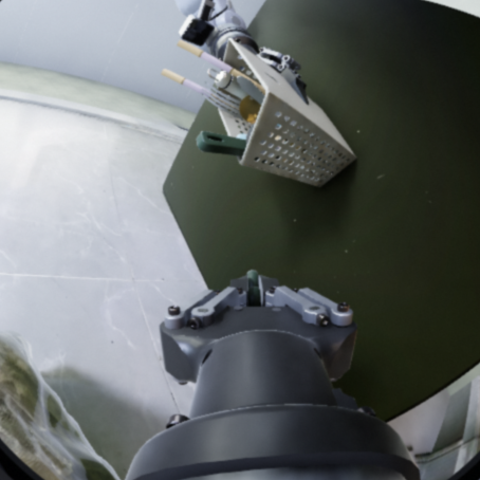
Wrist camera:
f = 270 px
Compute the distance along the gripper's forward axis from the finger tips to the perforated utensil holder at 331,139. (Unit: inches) 1.5
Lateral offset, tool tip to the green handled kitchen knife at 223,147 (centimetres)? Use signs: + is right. -2.5
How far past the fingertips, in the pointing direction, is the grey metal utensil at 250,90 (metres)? 0.032
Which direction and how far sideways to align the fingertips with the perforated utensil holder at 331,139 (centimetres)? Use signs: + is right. 7.9
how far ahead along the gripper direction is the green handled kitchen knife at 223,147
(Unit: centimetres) 0.5
